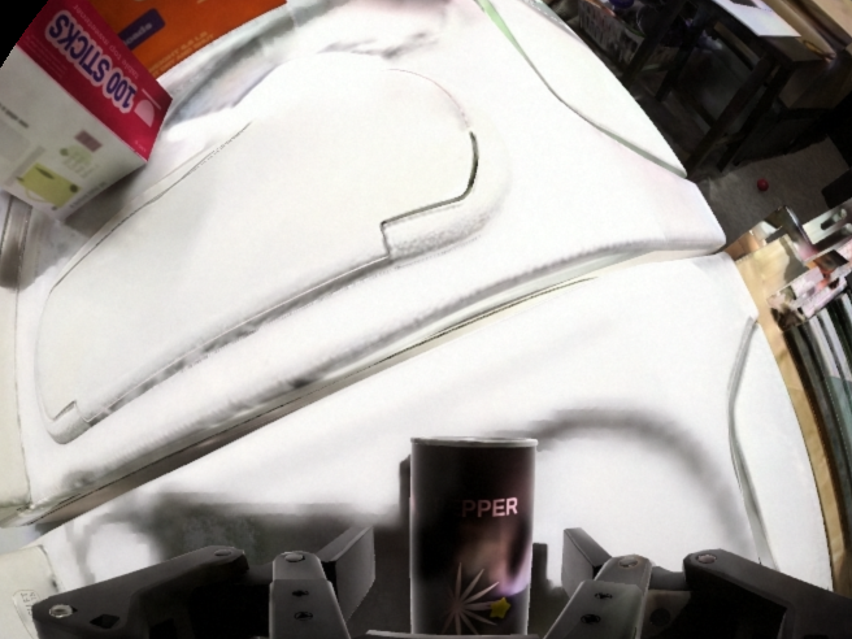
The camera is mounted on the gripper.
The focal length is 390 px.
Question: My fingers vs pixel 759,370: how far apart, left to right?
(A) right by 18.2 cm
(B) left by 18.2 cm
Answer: A

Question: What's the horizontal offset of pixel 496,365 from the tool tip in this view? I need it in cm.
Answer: Right by 1.1 cm.

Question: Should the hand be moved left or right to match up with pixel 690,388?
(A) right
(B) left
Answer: A

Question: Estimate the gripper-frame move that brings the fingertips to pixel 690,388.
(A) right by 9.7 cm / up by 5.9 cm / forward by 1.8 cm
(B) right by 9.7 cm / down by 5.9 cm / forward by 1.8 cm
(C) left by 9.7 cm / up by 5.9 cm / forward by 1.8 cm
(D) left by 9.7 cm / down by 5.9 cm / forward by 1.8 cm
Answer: A

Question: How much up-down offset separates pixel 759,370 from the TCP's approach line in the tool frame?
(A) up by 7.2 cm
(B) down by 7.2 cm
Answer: A

